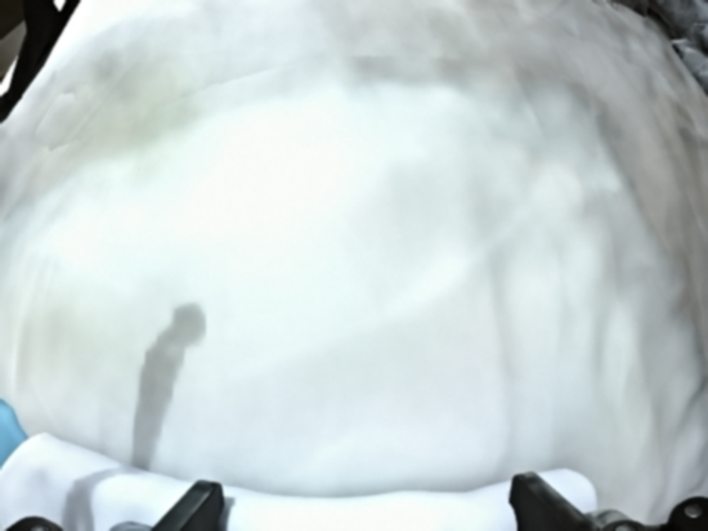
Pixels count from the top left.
Query: camera to the surface at 129,396 distance pls
Give it in mm.
Result: 95
Query: Say which is nearer to the lens: the surface at 335,248 or the surface at 278,108.
Result: surface at 335,248
Query: What's the as-the-crow-flies distance from the surface at 422,136 to the surface at 129,396 in mm?
Result: 158
Query: Looking at this photo, what's the depth of the surface at 546,302 in mm?
Result: 122
